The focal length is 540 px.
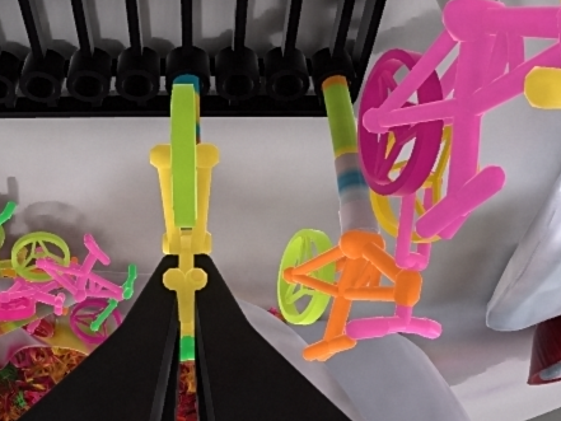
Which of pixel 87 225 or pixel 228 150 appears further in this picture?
pixel 87 225

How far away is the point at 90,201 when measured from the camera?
21.9 cm

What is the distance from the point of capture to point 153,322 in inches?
3.15

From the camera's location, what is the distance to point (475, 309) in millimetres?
396

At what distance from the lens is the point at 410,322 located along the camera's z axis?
0.369ft

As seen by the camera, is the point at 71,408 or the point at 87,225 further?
the point at 87,225

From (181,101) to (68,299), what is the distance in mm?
189

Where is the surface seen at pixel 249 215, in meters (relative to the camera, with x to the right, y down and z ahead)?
(-0.014, 0.002, 0.240)

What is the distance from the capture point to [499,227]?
0.279 metres

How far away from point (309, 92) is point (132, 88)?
0.192 feet

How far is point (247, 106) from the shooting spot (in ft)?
0.557

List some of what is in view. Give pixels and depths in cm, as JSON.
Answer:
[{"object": "yellow toy bicycle", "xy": [185, 221], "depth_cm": 9.6}, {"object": "pink toy bicycle", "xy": [486, 19], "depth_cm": 7.0}]

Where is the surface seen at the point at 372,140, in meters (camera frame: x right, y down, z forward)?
(0.020, -0.014, 0.112)

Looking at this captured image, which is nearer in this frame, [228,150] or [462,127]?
[462,127]

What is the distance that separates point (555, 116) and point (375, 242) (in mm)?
124

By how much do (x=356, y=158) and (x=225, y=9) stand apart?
0.055 metres

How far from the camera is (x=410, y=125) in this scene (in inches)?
3.94

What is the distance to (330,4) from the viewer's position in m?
0.145
